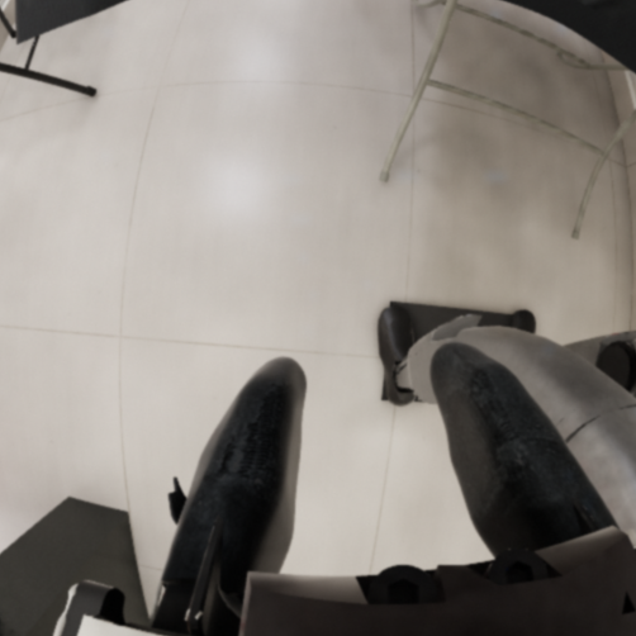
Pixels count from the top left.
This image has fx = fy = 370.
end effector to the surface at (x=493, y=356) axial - 16 centimetres
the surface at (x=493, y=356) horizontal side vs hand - Right
